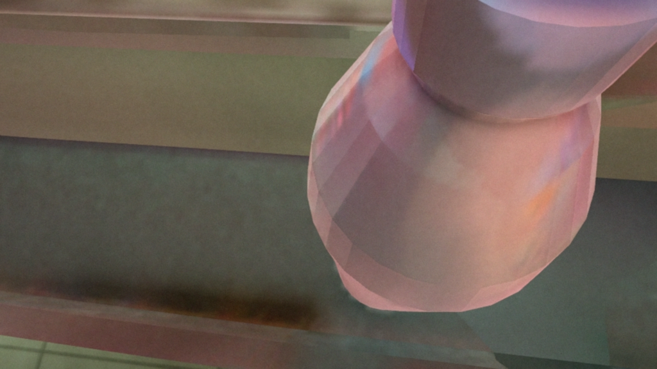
In this image, the depth of the spot at pixel (529,245) is roughly 7.2 cm.
The camera's distance to the spot at pixel (591,133) comes out to 6.0 cm.
Subtracting the depth of the spot at pixel (518,52) from that of the spot at pixel (508,210) gives 2.7 cm.
From where the picture was taken, the spot at pixel (525,162) is about 5.7 cm away.
Seen from the camera, the spot at pixel (575,219) lies at a depth of 7.6 cm.
The range from the camera to the spot at pixel (510,261) is 7.5 cm.
